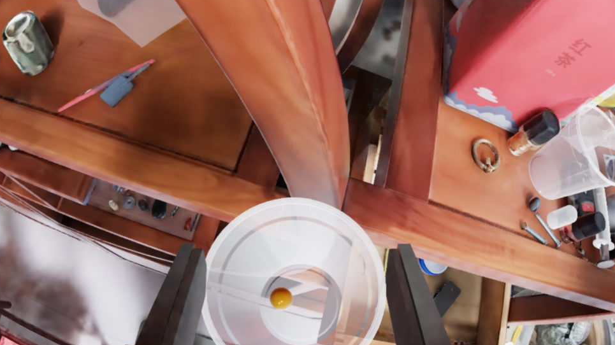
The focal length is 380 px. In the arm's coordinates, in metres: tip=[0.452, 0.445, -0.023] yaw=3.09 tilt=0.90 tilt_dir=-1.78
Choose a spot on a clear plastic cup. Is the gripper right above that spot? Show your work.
Clear plastic cup: at (318, 328)
Where the gripper would land: (271, 282)
Gap right in the image ≈ 0.021 m
Gap up in the image ≈ -0.022 m
Image right, in the arm's axes = (cos(yaw), sin(yaw)) = (cos(3.09), sin(3.09)) = (-0.999, 0.052)
Image up, in the arm's axes = (-sin(yaw), cos(yaw)) = (-0.052, -0.999)
Move = gap right · image right + gap up · image up = 0.021 · (-0.999, 0.052) + (-0.022) · (-0.052, -0.999) = (-0.020, 0.023) m
Target = tip + move = (0.452, 0.445) + (-0.020, 0.023) = (0.432, 0.468) m
Distance to move = √((-0.020)² + 0.023²) = 0.030 m
Lined up (within 0.02 m)? 0.030 ≥ 0.02, so no
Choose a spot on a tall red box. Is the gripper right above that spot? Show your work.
Tall red box: at (540, 42)
Where the gripper would land: (271, 282)
Gap right in the image ≈ 0.141 m
Gap up in the image ≈ 0.125 m
Image right, in the arm's axes = (cos(yaw), sin(yaw)) = (cos(3.09), sin(3.09)) = (-0.999, 0.052)
Image up, in the arm's axes = (-sin(yaw), cos(yaw)) = (-0.052, -0.999)
Move = gap right · image right + gap up · image up = 0.141 · (-0.999, 0.052) + 0.125 · (-0.052, -0.999) = (-0.147, -0.118) m
Target = tip + move = (0.452, 0.445) + (-0.147, -0.118) = (0.305, 0.327) m
Distance to move = √((-0.147)² + (-0.118)²) = 0.189 m
Lined up (within 0.02 m)? 0.189 ≥ 0.02, so no
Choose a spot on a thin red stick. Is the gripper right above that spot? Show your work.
Thin red stick: at (88, 94)
Where the gripper would land: (271, 282)
Gap right in the image ≈ -0.150 m
Gap up in the image ≈ 0.143 m
Image right, in the arm's axes = (cos(yaw), sin(yaw)) = (cos(3.09), sin(3.09)) = (-0.999, 0.052)
Image up, in the arm's axes = (-sin(yaw), cos(yaw)) = (-0.052, -0.999)
Move = gap right · image right + gap up · image up = -0.150 · (-0.999, 0.052) + 0.143 · (-0.052, -0.999) = (0.142, -0.151) m
Target = tip + move = (0.452, 0.445) + (0.142, -0.151) = (0.594, 0.294) m
Distance to move = √(0.142² + (-0.151)²) = 0.207 m
Lined up (within 0.02 m)? 0.207 ≥ 0.02, so no
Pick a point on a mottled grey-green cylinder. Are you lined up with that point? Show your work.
Mottled grey-green cylinder: at (32, 48)
Where the gripper would land: (271, 282)
Gap right in the image ≈ -0.202 m
Gap up in the image ≈ 0.170 m
Image right, in the arm's axes = (cos(yaw), sin(yaw)) = (cos(3.09), sin(3.09)) = (-0.999, 0.052)
Image up, in the arm's axes = (-sin(yaw), cos(yaw)) = (-0.052, -0.999)
Move = gap right · image right + gap up · image up = -0.202 · (-0.999, 0.052) + 0.170 · (-0.052, -0.999) = (0.193, -0.180) m
Target = tip + move = (0.452, 0.445) + (0.193, -0.180) = (0.645, 0.265) m
Distance to move = √(0.193² + (-0.180)²) = 0.264 m
Lined up (within 0.02 m)? 0.264 ≥ 0.02, so no
